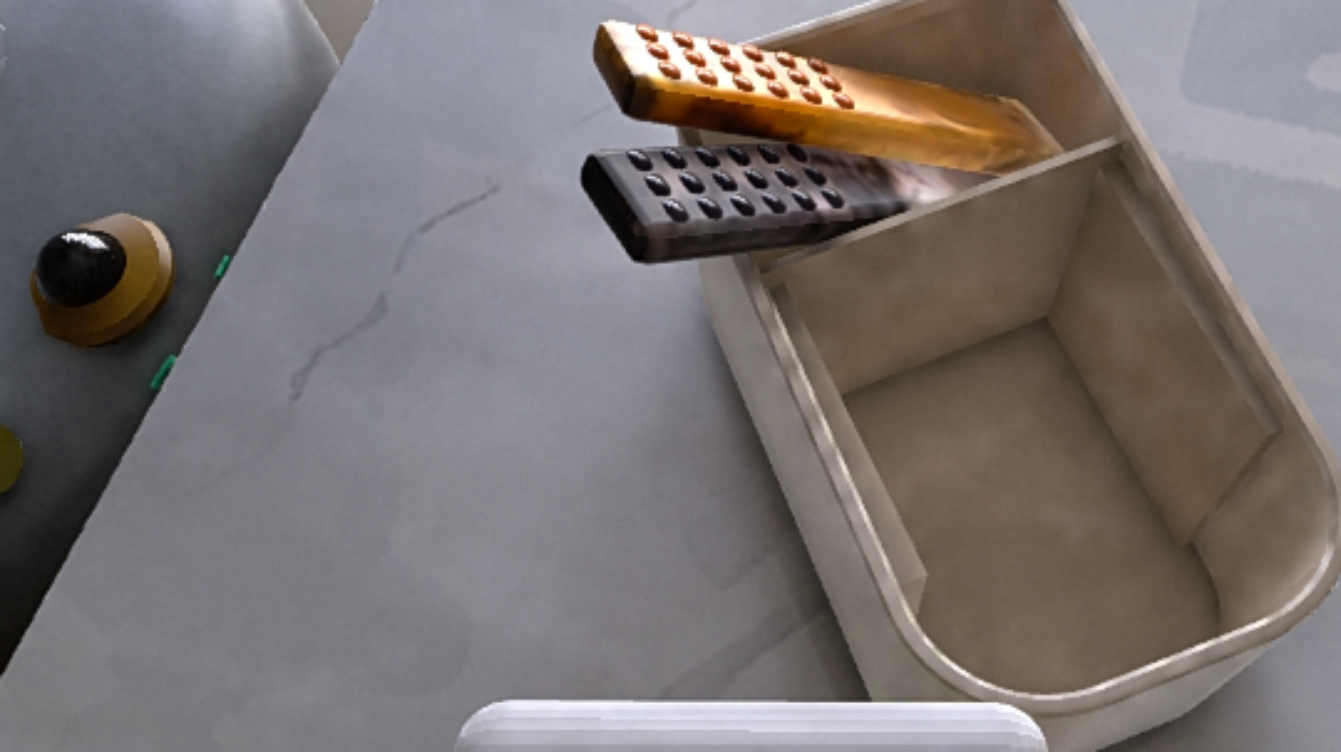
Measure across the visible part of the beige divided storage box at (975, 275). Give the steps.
Physical span ~ 22.7 cm
Opposite edges: (860, 4), (1165, 722)
Apparent span = sqrt((1165 - 860)**2 + (722 - 4)**2) = 780 px
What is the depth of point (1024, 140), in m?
0.374
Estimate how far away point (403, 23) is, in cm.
48.8
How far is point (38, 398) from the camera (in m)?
0.557
